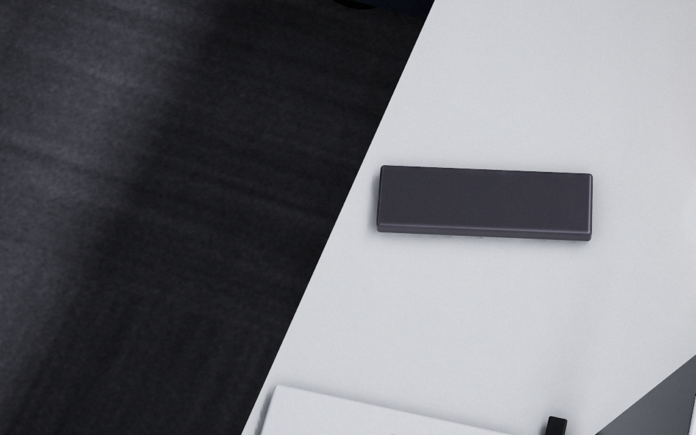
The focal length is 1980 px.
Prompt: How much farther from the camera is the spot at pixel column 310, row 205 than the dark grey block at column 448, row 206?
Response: 0.89 meters

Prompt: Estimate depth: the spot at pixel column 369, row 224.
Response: 1.45 meters

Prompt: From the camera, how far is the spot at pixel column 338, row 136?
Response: 2.37 meters

